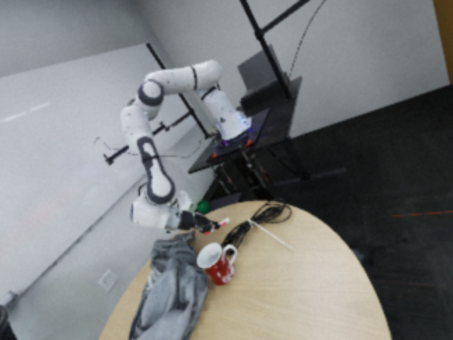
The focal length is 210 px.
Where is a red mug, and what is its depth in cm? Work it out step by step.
Location: (205, 260)
Opposite edges: (196, 262), (233, 265)
Span in pixels = sqrt((233 - 196)^2 + (265 - 262)^2) = 37 px
Actual span: about 12.3 cm
Depth = focal length * actual span / span in pixels = 210 * 12.3 / 37 = 69.8 cm
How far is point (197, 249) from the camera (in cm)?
88.6
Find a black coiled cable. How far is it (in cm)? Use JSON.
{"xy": [266, 214], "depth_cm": 78.2}
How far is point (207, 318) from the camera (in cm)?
60.3
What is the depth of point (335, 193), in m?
1.689
